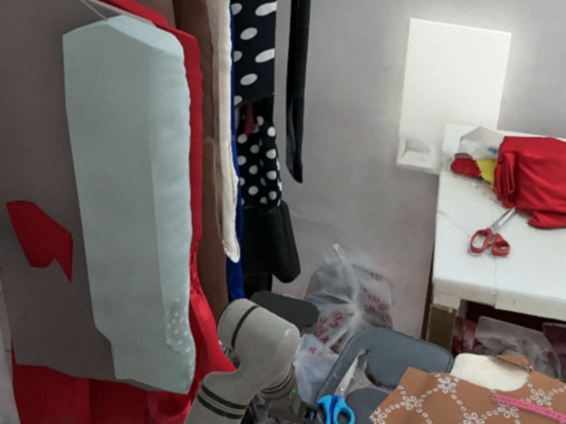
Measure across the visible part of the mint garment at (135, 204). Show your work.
True size ≈ 15.5 cm
Opposite edges: (80, 207), (189, 202)
Size in the image = √((189 − 80)² + (207 − 202)²) = 109 px
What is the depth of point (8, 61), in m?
0.989
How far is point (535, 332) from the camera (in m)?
1.607
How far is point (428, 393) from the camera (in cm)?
117.2
